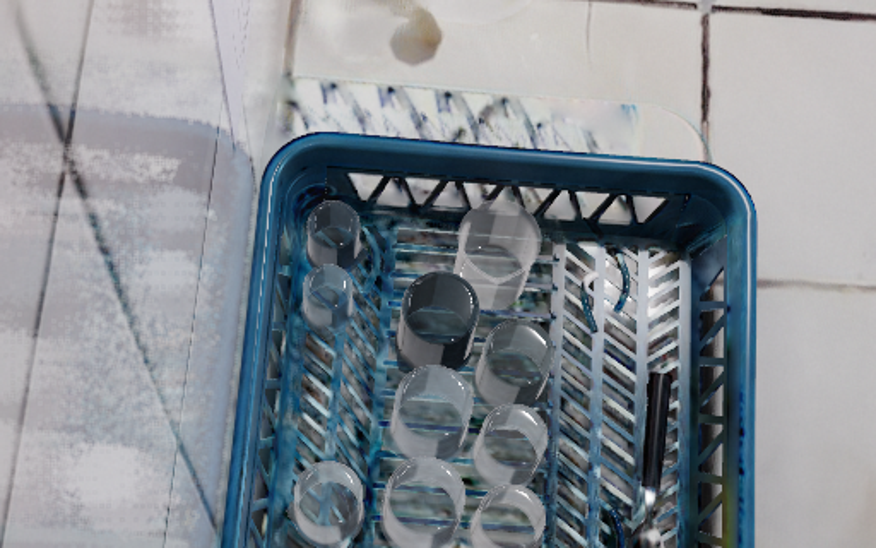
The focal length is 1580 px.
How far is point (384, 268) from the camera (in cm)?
100.5
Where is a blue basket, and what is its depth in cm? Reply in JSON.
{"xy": [709, 199], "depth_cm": 97.7}
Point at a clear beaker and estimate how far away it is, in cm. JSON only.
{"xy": [319, 310], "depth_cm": 95.1}
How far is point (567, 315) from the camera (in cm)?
100.1
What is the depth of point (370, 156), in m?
0.963
